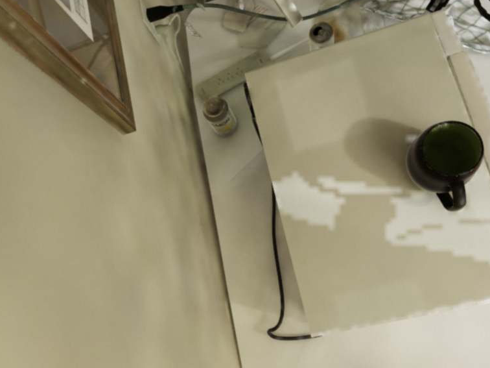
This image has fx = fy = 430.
Tell me if the black mug at pixel (x=435, y=159) would slide into a 7 cm opening without touching the sides. No
Estimate, in the real 3D scene, the distance from the white microwave at pixel (x=314, y=102) to the black mug at pixel (x=435, y=159). (Unit: centimeters) 23.7
